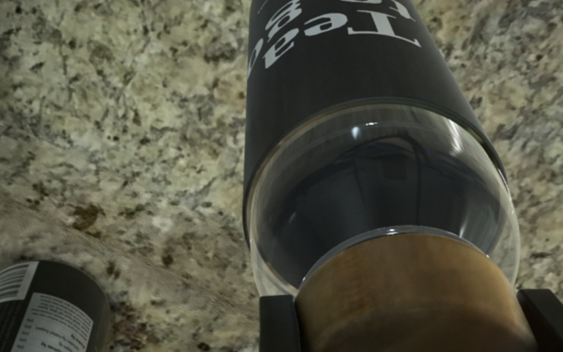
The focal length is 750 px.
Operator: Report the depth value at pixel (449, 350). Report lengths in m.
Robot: 0.139
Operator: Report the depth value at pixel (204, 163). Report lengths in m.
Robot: 0.495
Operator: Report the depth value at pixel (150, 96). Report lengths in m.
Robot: 0.469
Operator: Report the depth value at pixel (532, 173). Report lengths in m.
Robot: 0.508
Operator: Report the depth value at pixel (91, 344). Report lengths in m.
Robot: 0.355
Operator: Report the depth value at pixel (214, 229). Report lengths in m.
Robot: 0.510
